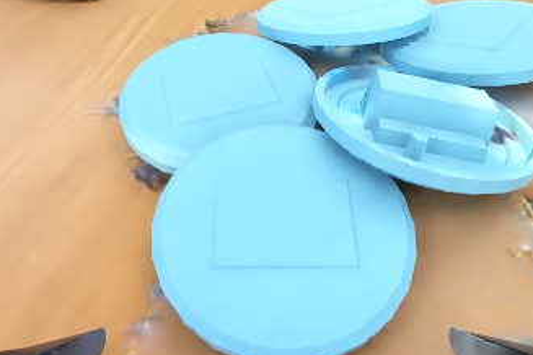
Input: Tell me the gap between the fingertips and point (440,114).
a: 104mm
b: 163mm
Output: a
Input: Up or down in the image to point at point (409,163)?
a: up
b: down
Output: a
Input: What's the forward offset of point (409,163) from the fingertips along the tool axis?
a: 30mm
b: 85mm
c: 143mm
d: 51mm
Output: a
